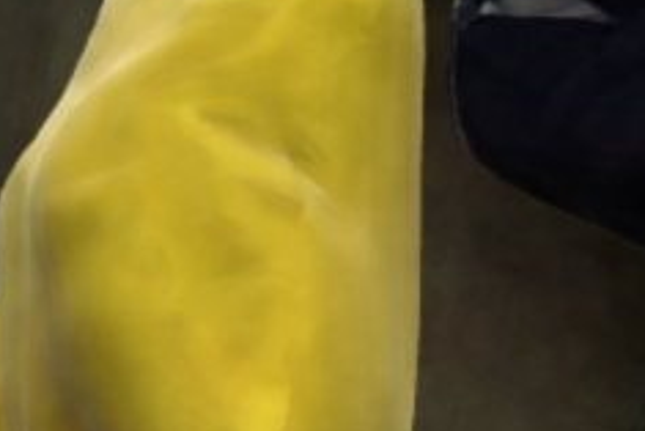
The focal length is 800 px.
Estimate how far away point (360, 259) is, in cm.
18.6
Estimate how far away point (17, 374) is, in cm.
22.3
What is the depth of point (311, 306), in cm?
15.2
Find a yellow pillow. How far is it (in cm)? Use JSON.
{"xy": [149, 333], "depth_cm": 14.8}
